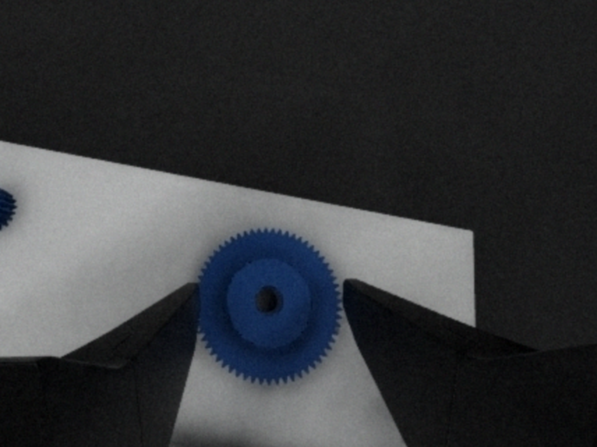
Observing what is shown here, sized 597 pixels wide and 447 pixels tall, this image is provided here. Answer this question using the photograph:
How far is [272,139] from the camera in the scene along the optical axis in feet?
0.546

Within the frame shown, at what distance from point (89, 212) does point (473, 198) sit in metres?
0.195

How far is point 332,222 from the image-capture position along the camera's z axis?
154 millimetres

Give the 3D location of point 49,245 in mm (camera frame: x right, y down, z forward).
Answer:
(-120, 11, 127)

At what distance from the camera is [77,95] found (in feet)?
0.500

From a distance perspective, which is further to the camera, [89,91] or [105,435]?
[89,91]

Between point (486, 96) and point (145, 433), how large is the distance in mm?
224

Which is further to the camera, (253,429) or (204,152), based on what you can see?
(204,152)

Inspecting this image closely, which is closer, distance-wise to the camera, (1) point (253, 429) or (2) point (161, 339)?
(2) point (161, 339)

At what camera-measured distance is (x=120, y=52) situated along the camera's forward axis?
0.536 ft

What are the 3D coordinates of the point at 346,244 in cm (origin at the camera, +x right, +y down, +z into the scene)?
(2.0, 0.9, 15.3)

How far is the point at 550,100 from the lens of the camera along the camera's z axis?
201 millimetres

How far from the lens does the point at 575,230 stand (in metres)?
0.182

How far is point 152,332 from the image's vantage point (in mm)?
65

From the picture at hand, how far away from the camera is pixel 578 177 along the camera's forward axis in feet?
0.624

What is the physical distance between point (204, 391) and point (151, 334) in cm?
7.8
